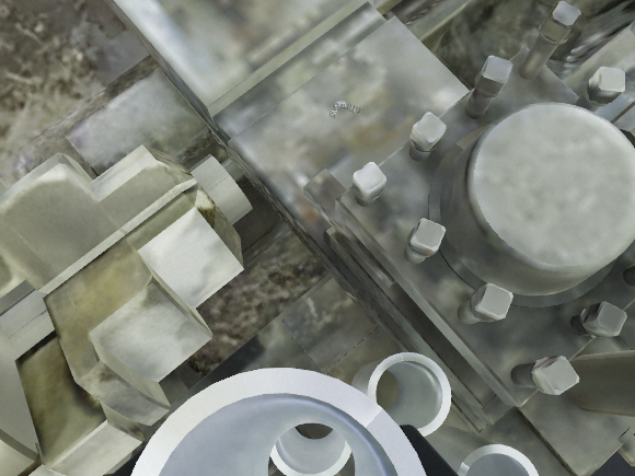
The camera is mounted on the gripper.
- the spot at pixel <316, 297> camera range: 49 cm
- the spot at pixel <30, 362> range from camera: 29 cm
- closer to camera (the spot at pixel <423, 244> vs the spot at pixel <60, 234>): the spot at pixel <423, 244>
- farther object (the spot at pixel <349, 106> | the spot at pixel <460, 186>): the spot at pixel <349, 106>
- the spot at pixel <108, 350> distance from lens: 27 cm
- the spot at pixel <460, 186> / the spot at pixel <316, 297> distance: 24 cm
